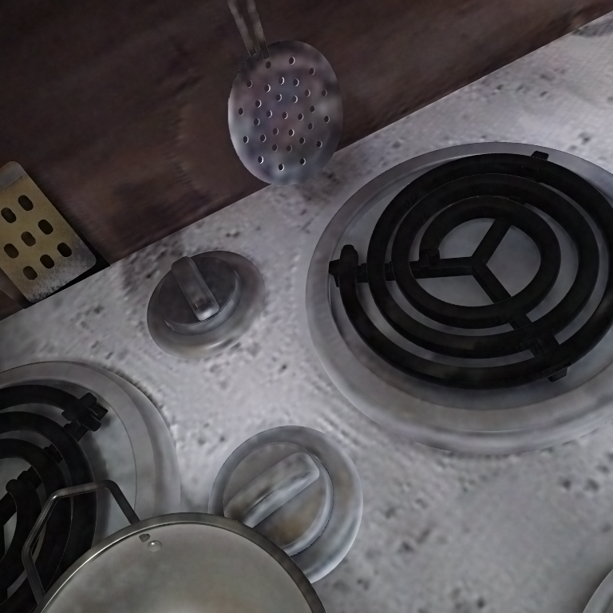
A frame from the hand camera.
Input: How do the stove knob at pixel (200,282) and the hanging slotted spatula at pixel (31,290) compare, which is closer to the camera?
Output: the hanging slotted spatula
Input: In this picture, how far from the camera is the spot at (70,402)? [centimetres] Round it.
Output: 23cm
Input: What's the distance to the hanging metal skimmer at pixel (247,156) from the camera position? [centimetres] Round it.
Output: 19cm
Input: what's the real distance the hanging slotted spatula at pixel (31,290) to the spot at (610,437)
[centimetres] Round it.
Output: 20cm
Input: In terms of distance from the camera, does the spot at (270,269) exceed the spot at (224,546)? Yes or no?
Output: yes
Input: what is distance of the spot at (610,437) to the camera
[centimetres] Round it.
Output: 19cm
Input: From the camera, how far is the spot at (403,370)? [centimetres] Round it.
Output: 20cm
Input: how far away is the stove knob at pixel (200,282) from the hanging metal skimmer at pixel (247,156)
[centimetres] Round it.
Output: 7cm
